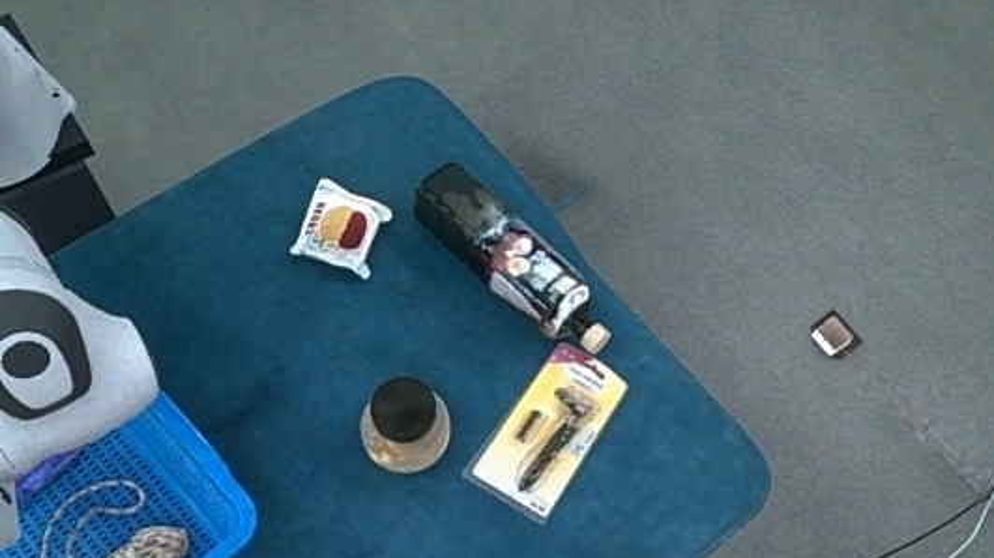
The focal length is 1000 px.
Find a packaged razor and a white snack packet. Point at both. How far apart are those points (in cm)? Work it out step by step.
Packaged razor: at (545, 425), depth: about 110.5 cm
White snack packet: at (349, 216), depth: about 113.1 cm
Offset across the image: about 32.7 cm
Depth offset = 113.1 - 110.5 = 2.6 cm
Straight-line distance = sqrt(offset across the image^2 + depth offset^2) = sqrt(32.7^2 + 2.6^2) = 32.8 cm
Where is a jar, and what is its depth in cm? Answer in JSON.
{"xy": [425, 457], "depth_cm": 102.4}
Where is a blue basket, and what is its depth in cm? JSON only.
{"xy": [214, 506], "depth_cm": 99.0}
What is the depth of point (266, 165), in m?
1.18
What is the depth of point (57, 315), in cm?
73.7
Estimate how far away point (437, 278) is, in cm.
115.6
